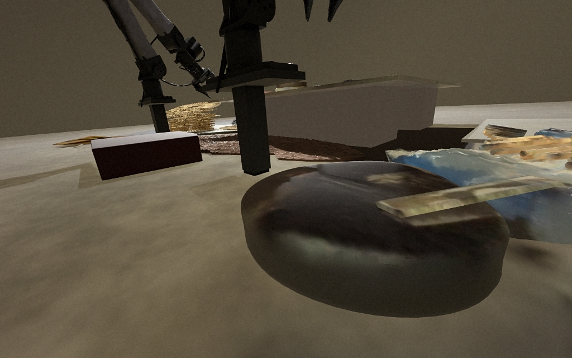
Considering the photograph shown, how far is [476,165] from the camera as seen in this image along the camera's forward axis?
0.290 meters

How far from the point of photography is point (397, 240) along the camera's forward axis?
0.124 meters

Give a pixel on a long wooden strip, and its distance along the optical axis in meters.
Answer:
(471, 192), 0.187 meters

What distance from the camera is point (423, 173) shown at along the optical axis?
252 millimetres

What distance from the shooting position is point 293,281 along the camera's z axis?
0.133m

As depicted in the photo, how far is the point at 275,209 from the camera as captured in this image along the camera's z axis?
0.154m

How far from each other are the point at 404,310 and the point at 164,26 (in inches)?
42.12

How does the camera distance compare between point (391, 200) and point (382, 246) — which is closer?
point (382, 246)

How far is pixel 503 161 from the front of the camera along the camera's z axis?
0.297 metres

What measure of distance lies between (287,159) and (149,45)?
2.267ft

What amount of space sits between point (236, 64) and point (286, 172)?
0.214 metres

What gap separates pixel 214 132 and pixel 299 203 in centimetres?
116.5

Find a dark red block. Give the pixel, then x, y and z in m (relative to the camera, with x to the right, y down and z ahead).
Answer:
(117, 150), at (-0.360, -0.060, 0.458)

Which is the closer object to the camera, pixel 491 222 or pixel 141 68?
pixel 491 222

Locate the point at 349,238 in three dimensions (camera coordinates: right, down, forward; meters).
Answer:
(0.036, 0.034, 0.123)

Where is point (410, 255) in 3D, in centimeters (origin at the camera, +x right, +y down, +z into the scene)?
(6.6, 4.0, 11.4)

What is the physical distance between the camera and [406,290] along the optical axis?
11.6cm

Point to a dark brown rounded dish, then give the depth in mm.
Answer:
(441,257), 115 mm

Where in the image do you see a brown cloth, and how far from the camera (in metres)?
(343,151), 0.546 metres

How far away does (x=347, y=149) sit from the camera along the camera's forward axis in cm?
57.6

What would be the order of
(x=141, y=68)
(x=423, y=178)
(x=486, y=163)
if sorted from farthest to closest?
(x=141, y=68) > (x=486, y=163) > (x=423, y=178)
